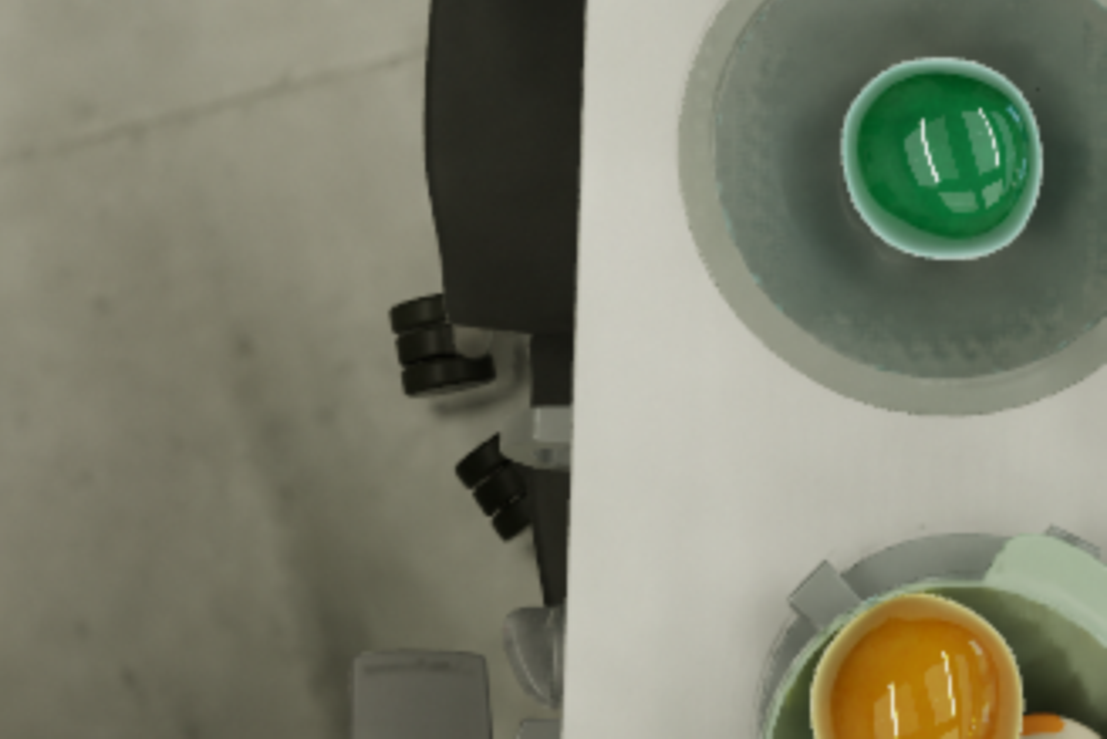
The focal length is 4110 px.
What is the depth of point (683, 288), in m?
1.300
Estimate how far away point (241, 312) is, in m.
2.196
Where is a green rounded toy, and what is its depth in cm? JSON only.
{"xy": [909, 136], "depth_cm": 131.1}
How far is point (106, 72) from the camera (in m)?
2.227
